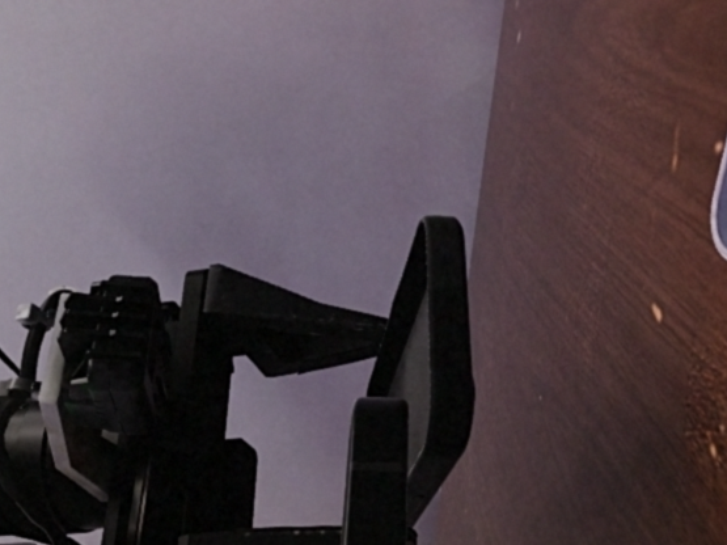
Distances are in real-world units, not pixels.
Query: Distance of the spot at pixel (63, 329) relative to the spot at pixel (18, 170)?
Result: 53.3 centimeters.
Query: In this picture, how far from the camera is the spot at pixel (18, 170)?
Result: 69.9 centimeters.
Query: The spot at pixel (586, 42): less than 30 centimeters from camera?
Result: No.
